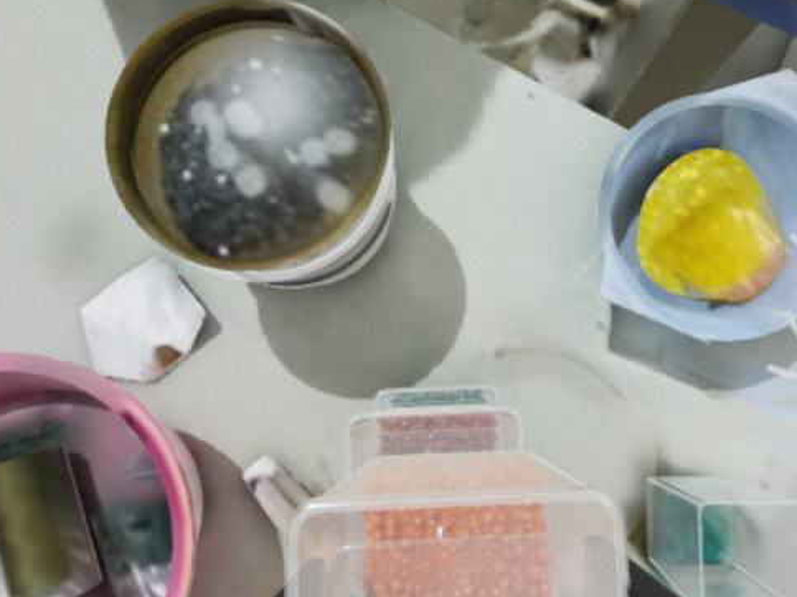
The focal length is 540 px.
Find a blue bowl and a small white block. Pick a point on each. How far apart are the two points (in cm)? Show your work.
Blue bowl: pixel (766, 126), depth ≈ 26.4 cm
Small white block: pixel (147, 338), depth ≈ 28.1 cm
Difference in the image plane ≈ 32.7 cm
Depth difference = 28.1 - 26.4 = 1.7 cm
Total distance = sqrt(difference in the image plane^2 + depth difference^2) = sqrt(32.7^2 + 1.7^2) = 32.7 cm
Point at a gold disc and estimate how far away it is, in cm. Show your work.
Position in the image: (256, 139)
Edge pixels: (105, 155), (389, 111)
Size in pixels = sqrt((389 - 105)^2 + (155 - 111)^2) = 287 px
Physical size ≈ 10.7 cm
Depth = focal length * physical size / size in pixels = 540 * 10.7 / 287 = 20.1 cm
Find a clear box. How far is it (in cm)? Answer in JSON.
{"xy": [718, 546], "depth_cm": 26.7}
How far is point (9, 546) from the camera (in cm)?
20.6
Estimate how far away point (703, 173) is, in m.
0.279
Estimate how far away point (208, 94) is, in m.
0.213
